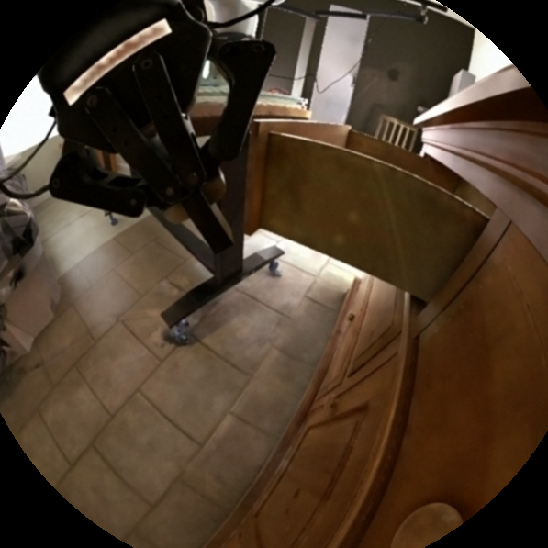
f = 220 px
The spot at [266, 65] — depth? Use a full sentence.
In camera coordinates, the spot at [266, 65] has a depth of 5.9 cm.
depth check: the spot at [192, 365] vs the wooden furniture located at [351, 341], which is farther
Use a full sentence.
For the spot at [192, 365] versus the wooden furniture located at [351, 341], the deeper object is the spot at [192, 365].
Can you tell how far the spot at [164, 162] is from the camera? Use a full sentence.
From the lens, the spot at [164, 162] is about 7.8 cm away.
